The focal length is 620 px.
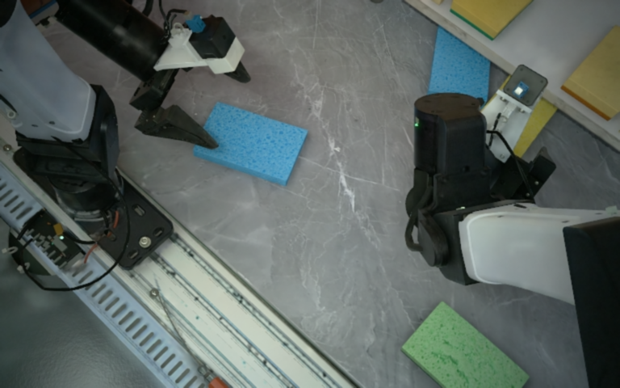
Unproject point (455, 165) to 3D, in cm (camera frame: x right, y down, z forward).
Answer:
(12.5, -2.5, 53.3)

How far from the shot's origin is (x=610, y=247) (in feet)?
0.961

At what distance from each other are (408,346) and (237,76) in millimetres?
364

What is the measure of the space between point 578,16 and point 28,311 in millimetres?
747

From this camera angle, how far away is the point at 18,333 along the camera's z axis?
642 millimetres

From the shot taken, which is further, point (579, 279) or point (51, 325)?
point (51, 325)

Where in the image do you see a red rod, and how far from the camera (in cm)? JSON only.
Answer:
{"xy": [214, 379], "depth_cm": 61.6}

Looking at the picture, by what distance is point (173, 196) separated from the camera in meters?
0.722

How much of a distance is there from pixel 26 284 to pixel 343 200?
1.188 feet

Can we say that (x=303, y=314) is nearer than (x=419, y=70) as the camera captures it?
Yes

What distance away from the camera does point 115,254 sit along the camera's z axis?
0.660 meters

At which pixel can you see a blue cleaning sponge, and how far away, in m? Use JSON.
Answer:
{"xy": [275, 140], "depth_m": 0.747}

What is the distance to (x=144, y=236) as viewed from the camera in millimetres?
671

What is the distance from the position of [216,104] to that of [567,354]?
494 mm

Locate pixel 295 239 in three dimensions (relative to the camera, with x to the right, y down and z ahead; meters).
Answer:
(-0.017, 0.052, 0.707)

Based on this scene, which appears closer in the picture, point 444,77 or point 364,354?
point 364,354

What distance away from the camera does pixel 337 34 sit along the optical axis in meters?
0.843

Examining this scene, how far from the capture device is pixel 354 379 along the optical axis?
0.642 m

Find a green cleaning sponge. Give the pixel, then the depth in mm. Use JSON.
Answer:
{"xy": [451, 353], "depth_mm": 640}

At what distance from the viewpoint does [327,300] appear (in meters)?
0.677
